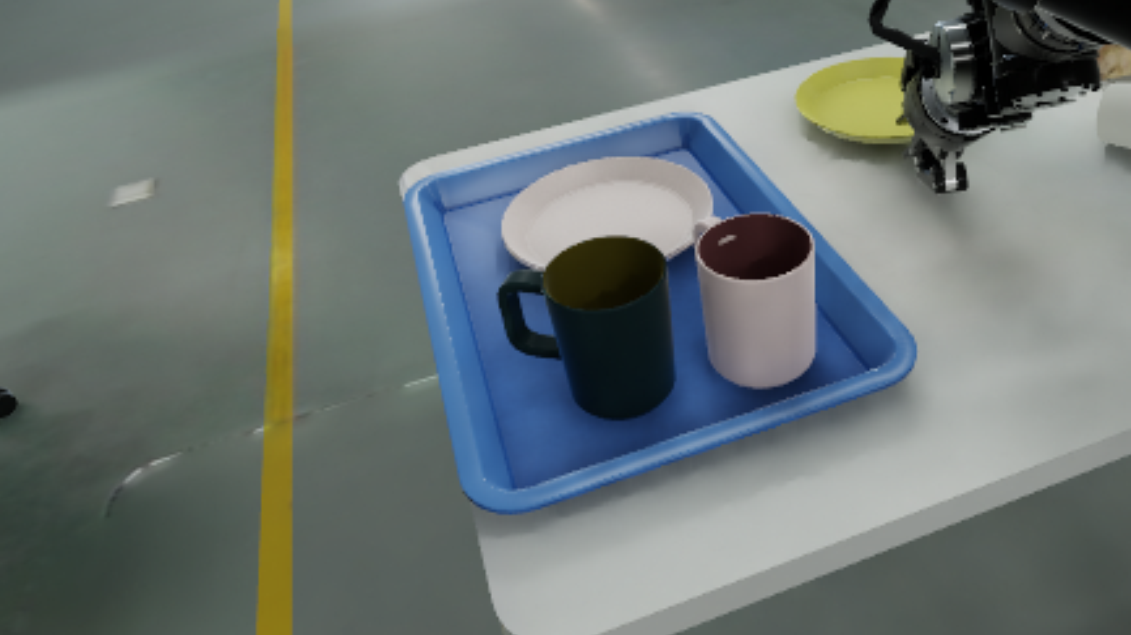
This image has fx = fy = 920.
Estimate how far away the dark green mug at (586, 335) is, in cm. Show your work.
Physical span ≈ 11.6 cm
Endpoints: (579, 243), (592, 415)
Apparent span = √((592 - 579)² + (415 - 243)²) = 172 px
Depth = focal length × physical span / apparent span = 920 × 11.6 / 172 = 62.0 cm
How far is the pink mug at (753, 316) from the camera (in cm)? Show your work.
Physical span ≈ 12.0 cm
Endpoints: (753, 214), (753, 388)
Apparent span = 388 - 214 = 174 px
Depth = focal length × physical span / apparent span = 920 × 12.0 / 174 = 63.4 cm
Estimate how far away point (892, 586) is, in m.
1.332
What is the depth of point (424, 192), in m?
0.869
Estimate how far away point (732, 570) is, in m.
0.523
